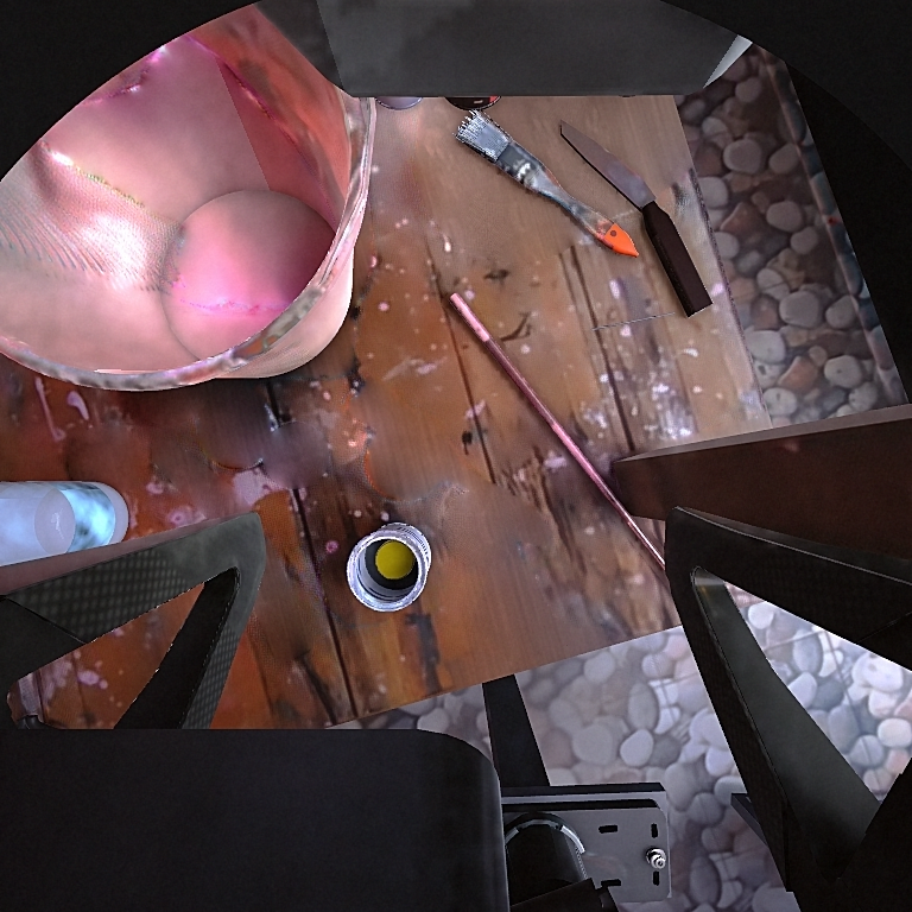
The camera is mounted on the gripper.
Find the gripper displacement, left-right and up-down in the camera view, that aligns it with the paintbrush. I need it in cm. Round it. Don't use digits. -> Right by seven centimetres and up by eleven centimetres
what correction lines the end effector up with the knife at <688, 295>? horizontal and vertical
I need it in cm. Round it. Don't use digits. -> Right by nineteen centimetres and up by two centimetres
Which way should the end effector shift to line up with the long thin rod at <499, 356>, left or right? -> Right
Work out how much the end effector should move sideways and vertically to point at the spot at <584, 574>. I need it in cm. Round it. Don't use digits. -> Right by ten centimetres and down by nineteen centimetres
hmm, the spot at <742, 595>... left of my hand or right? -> Right
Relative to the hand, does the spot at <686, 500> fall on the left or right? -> Right
